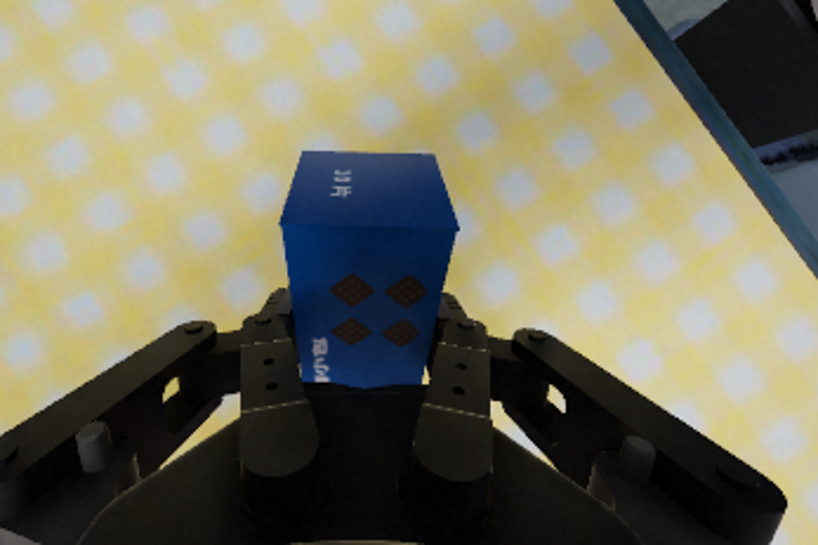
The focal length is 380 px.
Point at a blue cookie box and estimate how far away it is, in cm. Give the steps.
Position in the image: (380, 215)
Opposite edges: (287, 270), (447, 270)
Apparent span = 447 - 287 = 160 px
Real span ≈ 4.4 cm
Depth = focal length · real span / apparent span = 380 · 4.4 / 160 = 10.5 cm
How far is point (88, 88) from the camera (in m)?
0.31
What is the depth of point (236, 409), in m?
0.30
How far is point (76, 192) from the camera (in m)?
0.31
